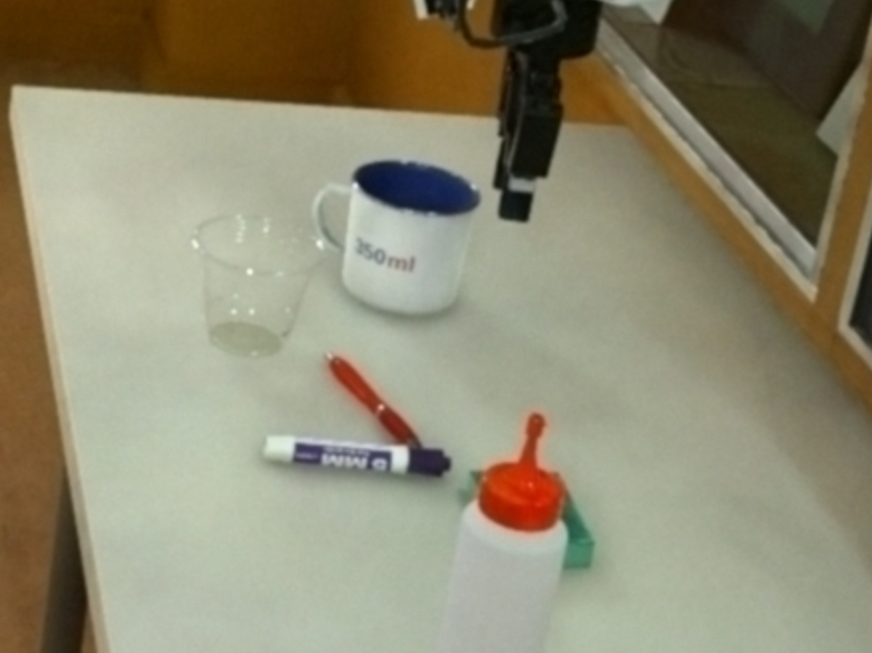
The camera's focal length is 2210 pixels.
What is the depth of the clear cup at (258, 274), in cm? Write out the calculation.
Physical size ≈ 10.6 cm
Endpoints: (258, 215), (258, 358)
Apparent size = 358 − 215 = 143 px
Distance from the camera = focal length × physical size ÷ apparent size = 2210 × 10.6 ÷ 143 = 163.8 cm
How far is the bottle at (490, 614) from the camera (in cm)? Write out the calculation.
Physical size ≈ 5.3 cm
Endpoints: (444, 605), (549, 626)
Apparent size = √((549 − 444)² + (626 − 605)²) = 107 px
Distance from the camera = focal length × physical size ÷ apparent size = 2210 × 5.3 ÷ 107 = 109.5 cm
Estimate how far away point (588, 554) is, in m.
1.347
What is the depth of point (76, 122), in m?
1.924
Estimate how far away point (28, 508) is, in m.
2.767
